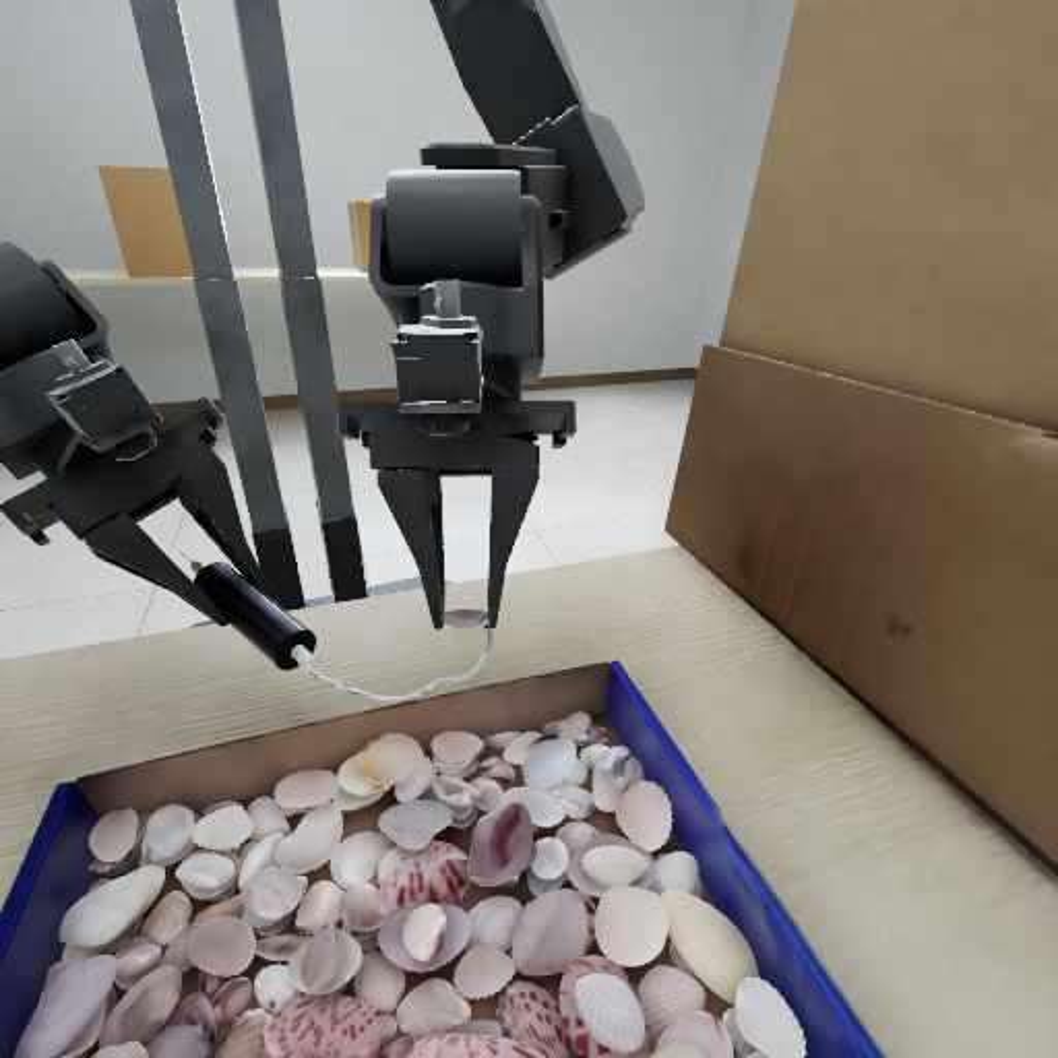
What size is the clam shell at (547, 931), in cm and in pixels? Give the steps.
Real size: about 3.2 cm
Opposite edges: (515, 931), (594, 931)
Size in pixels = 594 - 515 = 79 px
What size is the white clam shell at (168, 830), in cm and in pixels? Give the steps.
Real size: about 2.0 cm
Opposite edges: (147, 830), (192, 830)
Size in pixels = 192 - 147 = 45 px
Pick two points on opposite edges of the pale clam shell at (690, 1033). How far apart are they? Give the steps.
Real size: about 2.3 cm
Opposite edges: (663, 1032), (729, 1035)
Size in pixels = sqrt((729 - 663)^2 + (1035 - 1032)^2) = 66 px
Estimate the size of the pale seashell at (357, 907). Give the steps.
Real size: about 2.0 cm
Opposite edges: (338, 907), (387, 907)
Size in pixels = 387 - 338 = 49 px
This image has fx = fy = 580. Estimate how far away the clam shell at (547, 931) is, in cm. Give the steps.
Distance from the camera = focal length * real size / size in pixels = 580 * 3.2 / 79 = 23.5 cm
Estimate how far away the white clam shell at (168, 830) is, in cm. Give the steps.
Distance from the camera = focal length * real size / size in pixels = 580 * 2.0 / 45 = 25.8 cm
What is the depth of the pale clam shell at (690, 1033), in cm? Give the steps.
Distance from the camera = focal length * real size / size in pixels = 580 * 2.3 / 66 = 20.2 cm
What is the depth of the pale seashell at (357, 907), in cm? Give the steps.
Distance from the camera = focal length * real size / size in pixels = 580 * 2.0 / 49 = 23.7 cm
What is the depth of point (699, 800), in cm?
25.1
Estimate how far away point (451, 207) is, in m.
0.246
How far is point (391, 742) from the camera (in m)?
0.301
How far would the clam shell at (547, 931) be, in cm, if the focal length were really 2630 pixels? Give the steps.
Distance from the camera = focal length * real size / size in pixels = 2630 * 3.2 / 79 = 106.5 cm
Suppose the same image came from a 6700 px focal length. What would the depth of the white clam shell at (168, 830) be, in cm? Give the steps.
Distance from the camera = focal length * real size / size in pixels = 6700 * 2.0 / 45 = 297.8 cm
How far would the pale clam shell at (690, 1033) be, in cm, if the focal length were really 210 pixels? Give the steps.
Distance from the camera = focal length * real size / size in pixels = 210 * 2.3 / 66 = 7.3 cm
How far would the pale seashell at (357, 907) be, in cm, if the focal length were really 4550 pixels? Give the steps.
Distance from the camera = focal length * real size / size in pixels = 4550 * 2.0 / 49 = 185.7 cm
